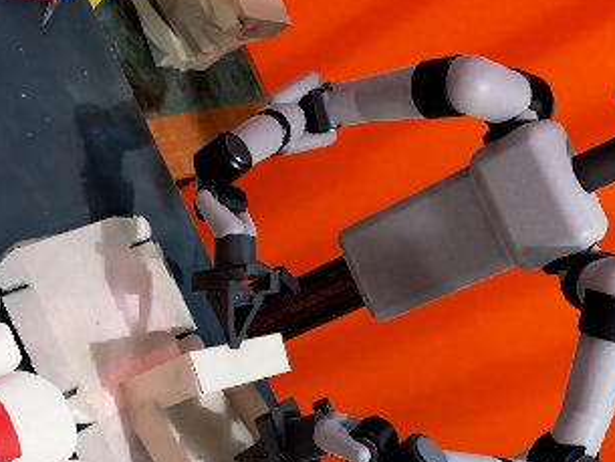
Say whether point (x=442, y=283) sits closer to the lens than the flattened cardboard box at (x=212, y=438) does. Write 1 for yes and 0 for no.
0
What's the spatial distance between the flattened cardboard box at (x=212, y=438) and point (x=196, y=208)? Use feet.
~1.0 feet
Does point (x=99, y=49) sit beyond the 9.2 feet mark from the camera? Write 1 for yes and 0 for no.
0
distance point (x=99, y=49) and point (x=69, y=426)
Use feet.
~2.1 feet
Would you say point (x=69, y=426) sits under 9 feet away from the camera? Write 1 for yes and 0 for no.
1
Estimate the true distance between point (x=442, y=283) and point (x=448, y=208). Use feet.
~0.4 feet
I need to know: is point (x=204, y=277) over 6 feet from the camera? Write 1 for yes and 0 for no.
0
